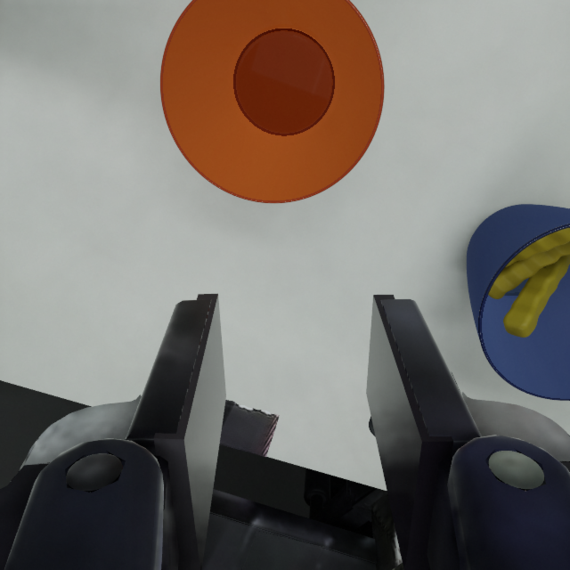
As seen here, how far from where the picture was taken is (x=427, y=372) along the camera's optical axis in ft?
0.240

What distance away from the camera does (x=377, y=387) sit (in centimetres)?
9.1

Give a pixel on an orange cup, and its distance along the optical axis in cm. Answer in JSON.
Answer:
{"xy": [273, 95], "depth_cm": 26.8}

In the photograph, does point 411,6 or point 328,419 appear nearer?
point 411,6

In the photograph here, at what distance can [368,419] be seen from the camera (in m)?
0.338

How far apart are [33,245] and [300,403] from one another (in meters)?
0.176

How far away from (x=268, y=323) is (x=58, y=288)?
0.120m

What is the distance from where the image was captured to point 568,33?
9.98 inches

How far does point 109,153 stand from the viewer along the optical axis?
286 mm

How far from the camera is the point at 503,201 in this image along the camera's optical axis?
0.284 metres

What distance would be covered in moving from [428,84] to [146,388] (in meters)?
0.238

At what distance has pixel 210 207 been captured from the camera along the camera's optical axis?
29.4 centimetres

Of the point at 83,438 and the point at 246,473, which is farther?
the point at 246,473

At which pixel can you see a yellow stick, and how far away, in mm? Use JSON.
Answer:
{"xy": [541, 282], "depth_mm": 270}

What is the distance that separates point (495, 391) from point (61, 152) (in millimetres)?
272

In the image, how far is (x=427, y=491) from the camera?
65 mm

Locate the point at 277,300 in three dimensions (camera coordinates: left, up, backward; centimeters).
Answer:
(0.4, -0.9, -31.2)

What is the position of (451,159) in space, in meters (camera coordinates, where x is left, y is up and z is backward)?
(-0.082, 0.062, -0.277)

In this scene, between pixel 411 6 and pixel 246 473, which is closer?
pixel 411 6
